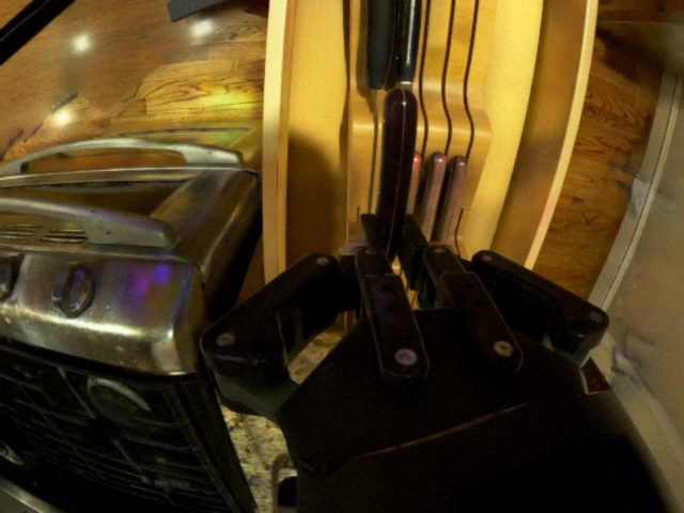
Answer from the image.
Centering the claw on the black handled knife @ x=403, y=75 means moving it 0.036 m right and 0.080 m up.
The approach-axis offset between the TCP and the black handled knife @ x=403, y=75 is 0.136 m.
